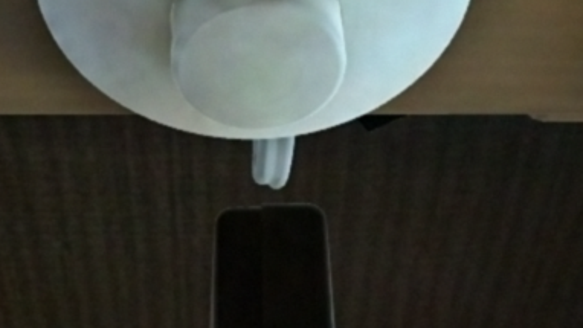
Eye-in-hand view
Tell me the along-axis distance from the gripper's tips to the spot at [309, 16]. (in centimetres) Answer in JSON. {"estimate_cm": 3.0}
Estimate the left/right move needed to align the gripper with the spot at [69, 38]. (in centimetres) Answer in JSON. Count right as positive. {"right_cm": -3.2}
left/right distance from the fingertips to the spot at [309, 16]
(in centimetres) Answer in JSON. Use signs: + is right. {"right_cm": 0.5}
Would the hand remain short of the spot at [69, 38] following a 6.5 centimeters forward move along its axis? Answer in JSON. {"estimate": false}
